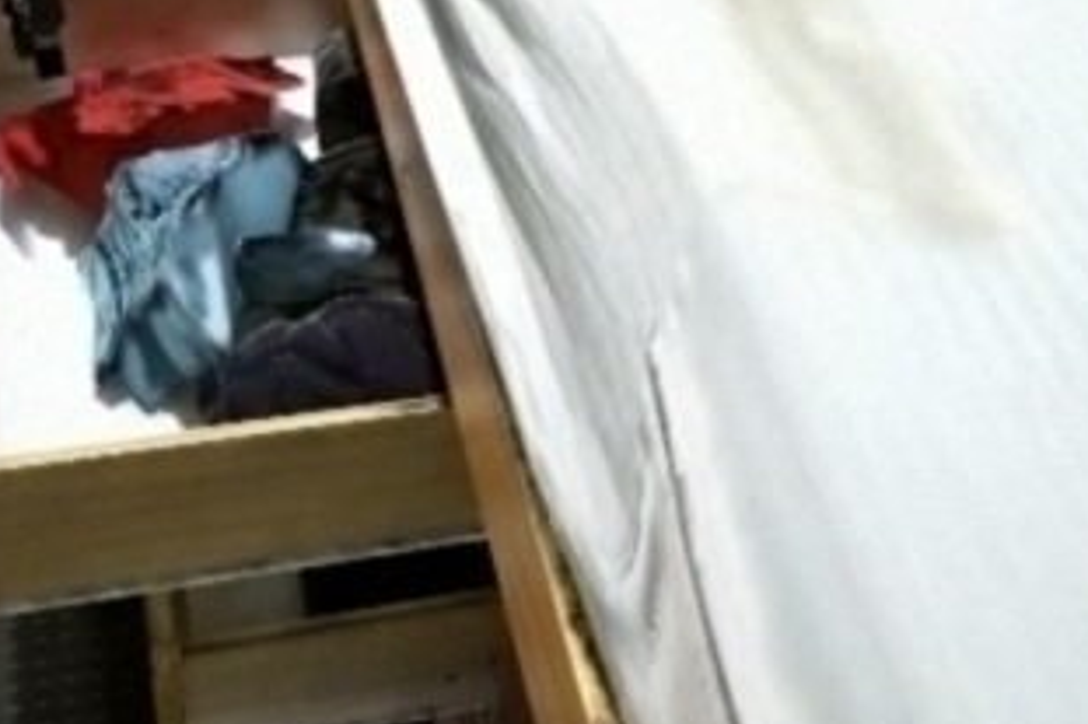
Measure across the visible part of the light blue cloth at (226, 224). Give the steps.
Physical size ≈ 21.3 cm
Opposite edges: (94, 323), (308, 164)
Apparent size = sqrt((308 - 94)^2 + (323 - 164)^2) = 267 px
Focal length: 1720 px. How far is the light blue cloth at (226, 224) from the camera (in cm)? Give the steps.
Depth = focal length * physical size / apparent size = 1720 * 21.3 / 267 = 137.2 cm
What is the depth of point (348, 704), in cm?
142.3
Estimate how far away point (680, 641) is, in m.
0.656
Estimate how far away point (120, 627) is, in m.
1.830
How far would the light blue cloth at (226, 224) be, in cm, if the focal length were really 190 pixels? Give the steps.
Depth = focal length * physical size / apparent size = 190 * 21.3 / 267 = 15.2 cm
